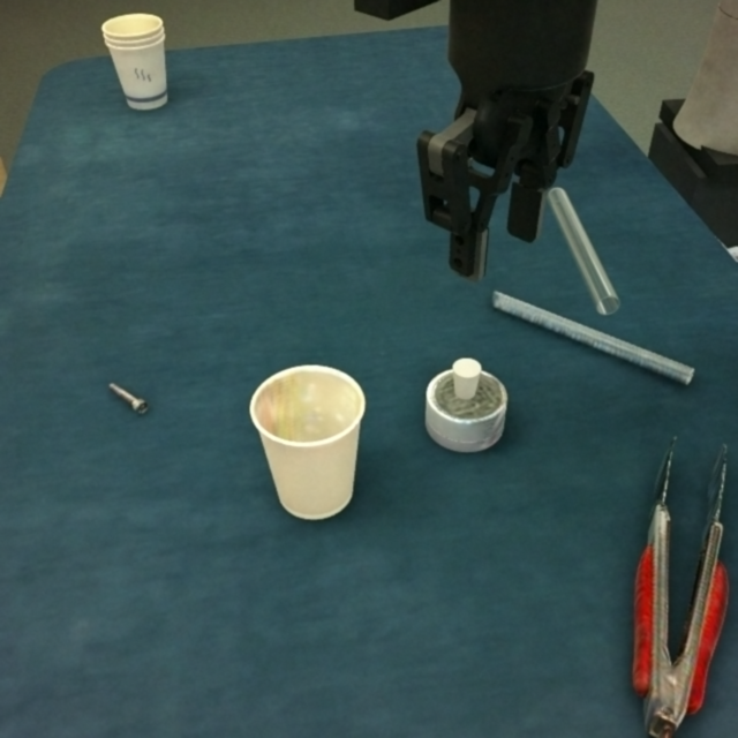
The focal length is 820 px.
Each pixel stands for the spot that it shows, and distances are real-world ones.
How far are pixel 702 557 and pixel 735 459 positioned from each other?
0.102 meters

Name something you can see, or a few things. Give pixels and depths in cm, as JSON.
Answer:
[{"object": "clear test tube", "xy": [605, 290], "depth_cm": 73.8}, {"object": "thin grey tube", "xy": [540, 317], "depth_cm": 72.5}, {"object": "white paper cup", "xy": [322, 420], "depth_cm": 59.3}, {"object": "white stopper", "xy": [467, 377], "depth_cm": 60.0}, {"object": "small white jar", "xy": [466, 421], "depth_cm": 60.1}]

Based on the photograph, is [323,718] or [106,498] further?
[106,498]

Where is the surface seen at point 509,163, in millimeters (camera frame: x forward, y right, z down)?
(455, 77, -114)

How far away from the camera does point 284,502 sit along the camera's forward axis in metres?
0.579

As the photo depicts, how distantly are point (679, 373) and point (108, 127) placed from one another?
2.496 ft

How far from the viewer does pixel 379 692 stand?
0.484 metres

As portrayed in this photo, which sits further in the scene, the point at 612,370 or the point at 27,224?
the point at 27,224

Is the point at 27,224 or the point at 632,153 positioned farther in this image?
the point at 632,153

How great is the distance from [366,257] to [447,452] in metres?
0.269

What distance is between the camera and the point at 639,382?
678 mm

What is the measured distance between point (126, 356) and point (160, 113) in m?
0.489

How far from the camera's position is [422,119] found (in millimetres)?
1050

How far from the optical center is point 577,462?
614mm

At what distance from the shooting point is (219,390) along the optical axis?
0.679 metres

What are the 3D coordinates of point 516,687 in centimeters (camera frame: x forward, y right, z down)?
(48.4, 8.6, 18.7)

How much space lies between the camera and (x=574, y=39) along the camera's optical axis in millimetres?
409

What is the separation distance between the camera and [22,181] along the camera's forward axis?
94.6 centimetres
